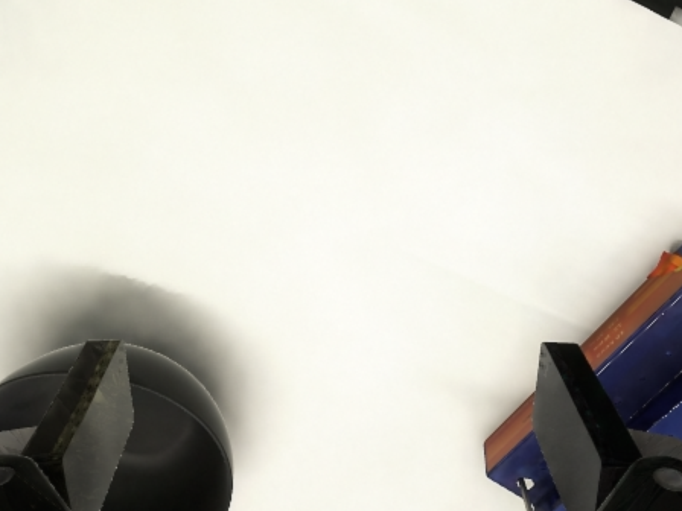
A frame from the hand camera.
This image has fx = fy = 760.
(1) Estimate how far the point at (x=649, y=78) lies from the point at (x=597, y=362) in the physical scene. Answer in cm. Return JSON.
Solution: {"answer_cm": 16.8}
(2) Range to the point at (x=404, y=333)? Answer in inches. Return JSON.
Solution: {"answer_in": 19.1}
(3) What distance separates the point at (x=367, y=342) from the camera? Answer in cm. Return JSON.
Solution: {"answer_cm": 49.1}
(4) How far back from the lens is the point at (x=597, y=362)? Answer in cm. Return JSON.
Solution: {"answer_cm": 44.9}
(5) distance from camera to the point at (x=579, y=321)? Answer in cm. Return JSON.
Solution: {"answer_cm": 46.7}
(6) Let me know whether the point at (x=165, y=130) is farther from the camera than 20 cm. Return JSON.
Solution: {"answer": true}
